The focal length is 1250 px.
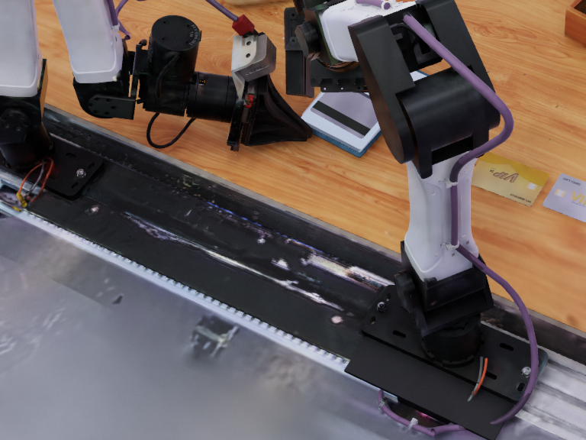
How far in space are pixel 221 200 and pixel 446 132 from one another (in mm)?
552

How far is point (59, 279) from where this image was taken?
149.5 centimetres

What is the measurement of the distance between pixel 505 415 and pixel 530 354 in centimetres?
7.8

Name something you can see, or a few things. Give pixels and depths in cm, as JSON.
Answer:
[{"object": "silver card", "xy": [559, 198], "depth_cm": 146.9}, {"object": "card holder", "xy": [343, 143], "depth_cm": 155.7}, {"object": "yellow card", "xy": [492, 167], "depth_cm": 150.9}]

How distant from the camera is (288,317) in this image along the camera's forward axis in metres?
1.418

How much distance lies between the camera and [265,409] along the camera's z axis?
135.5 cm

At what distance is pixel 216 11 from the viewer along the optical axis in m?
1.736

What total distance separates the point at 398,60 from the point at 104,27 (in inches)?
18.48

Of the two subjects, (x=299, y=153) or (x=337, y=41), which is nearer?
(x=337, y=41)

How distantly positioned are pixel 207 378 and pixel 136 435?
0.325 ft

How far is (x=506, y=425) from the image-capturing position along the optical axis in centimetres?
130.5

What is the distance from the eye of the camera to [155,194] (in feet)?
5.099

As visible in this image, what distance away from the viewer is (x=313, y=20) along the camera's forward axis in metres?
1.267

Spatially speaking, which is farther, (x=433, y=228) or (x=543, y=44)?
(x=543, y=44)

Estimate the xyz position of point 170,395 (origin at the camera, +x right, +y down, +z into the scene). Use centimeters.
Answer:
(-13.5, 19.3, 138.1)

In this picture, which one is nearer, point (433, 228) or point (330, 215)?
point (433, 228)

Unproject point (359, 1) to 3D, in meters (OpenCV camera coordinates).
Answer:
(0.062, -0.206, 1.180)

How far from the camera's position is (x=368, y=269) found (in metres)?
1.465
